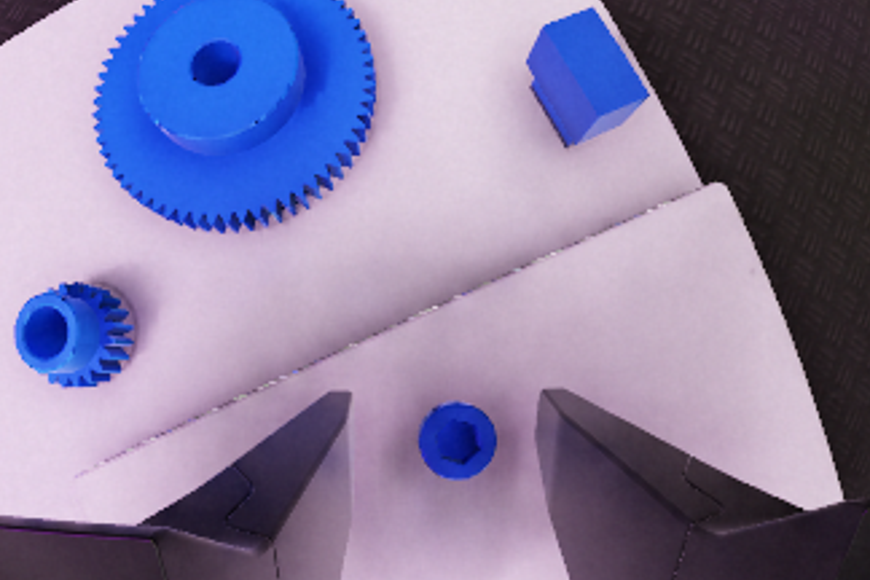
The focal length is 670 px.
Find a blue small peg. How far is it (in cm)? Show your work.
Pixel: (449, 449)
Opposite edges: (457, 400), (457, 480)
Size in the image = 480 − 400 = 80 px
Actual size ≈ 1.3 cm
Depth = focal length × actual size / size in the image = 670 × 1.3 / 80 = 10.9 cm
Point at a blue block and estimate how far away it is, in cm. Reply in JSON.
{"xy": [573, 60], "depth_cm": 11.2}
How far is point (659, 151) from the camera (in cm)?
13.8
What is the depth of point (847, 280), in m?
0.14
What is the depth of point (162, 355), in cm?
13.8
